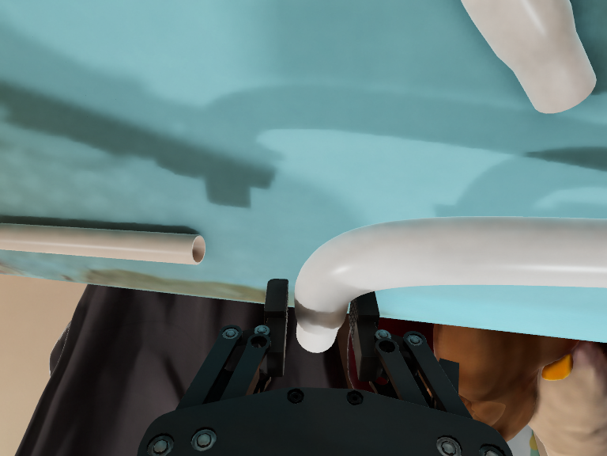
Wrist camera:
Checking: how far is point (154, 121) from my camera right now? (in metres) 0.193 metres.
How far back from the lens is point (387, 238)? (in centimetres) 12.3 centimetres.
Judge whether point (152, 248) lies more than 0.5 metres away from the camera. No.
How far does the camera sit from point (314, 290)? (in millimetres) 137 millimetres.
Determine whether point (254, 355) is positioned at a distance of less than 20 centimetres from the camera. Yes.
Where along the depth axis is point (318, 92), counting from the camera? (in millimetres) 162 millimetres.
